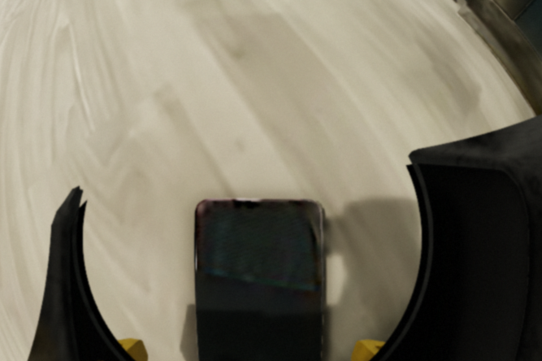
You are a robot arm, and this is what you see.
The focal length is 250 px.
Compute the x-y correction (tool frame, no approach) needed to point the gripper at the phone near 261,267. I need it in centimeters.
right by 0.6 cm / up by 1.8 cm
Camera distance of the phone near 261,267? I need it in centimeters.
12.9 cm
Where's point 188,93 relative to you, gripper frame, all three ways? I need it in centimeters.
left by 4.4 cm / up by 11.8 cm / forward by 10.6 cm
to point at point 457,121 how must the gripper move in left right and up down
I need it in centimeters.
right by 18.4 cm / up by 11.1 cm
How far above or below the gripper's pointing line is point 329,27 in the wrist camera image? I need it in centimeters.
up by 18.7 cm
Should the hand be moved left or right to match up with point 329,27?
right
